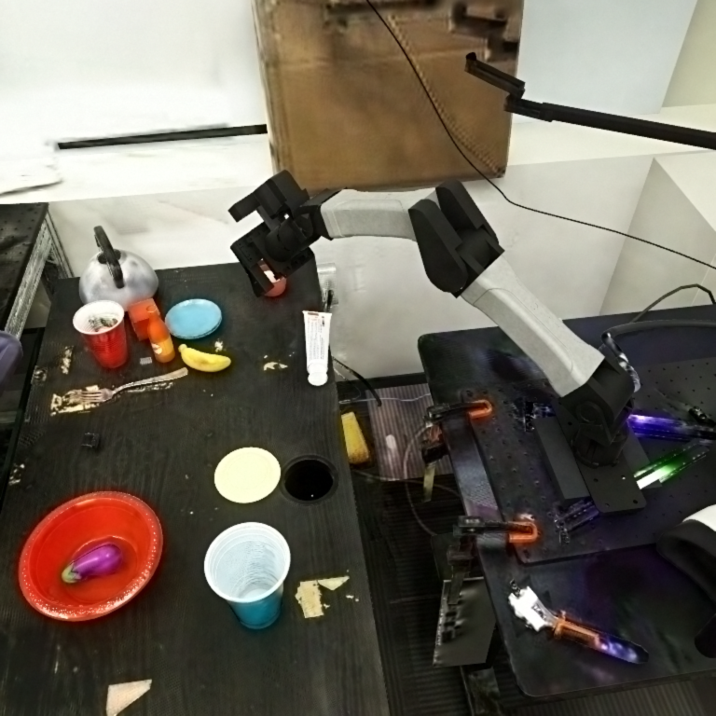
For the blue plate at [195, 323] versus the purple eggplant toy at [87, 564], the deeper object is the blue plate.
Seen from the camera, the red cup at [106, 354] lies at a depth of 112.8 centimetres.
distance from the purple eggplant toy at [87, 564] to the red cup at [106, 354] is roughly 37.2 centimetres
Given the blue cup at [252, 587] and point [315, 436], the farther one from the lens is point [315, 436].
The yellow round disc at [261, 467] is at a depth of 101.5 centimetres.
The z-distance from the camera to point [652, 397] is 108.6 centimetres.
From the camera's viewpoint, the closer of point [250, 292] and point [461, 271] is point [461, 271].
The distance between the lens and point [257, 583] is 89.6 centimetres.
